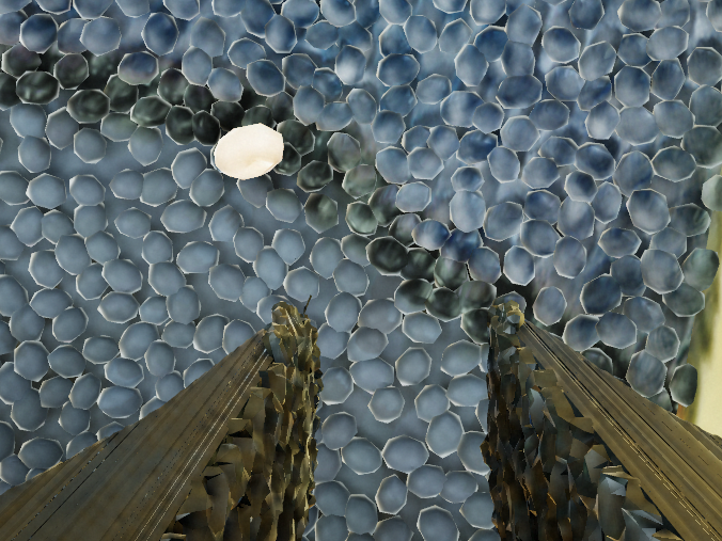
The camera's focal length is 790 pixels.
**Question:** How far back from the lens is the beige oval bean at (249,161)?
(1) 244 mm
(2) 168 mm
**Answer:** 2

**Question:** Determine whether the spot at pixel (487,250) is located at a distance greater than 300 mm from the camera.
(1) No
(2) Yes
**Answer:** 1

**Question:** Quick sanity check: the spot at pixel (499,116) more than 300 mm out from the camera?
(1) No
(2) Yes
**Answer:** 1

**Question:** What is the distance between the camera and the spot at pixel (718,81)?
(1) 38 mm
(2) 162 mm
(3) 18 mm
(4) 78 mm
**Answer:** 2

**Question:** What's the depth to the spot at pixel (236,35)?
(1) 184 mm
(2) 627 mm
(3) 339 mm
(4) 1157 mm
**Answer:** 1

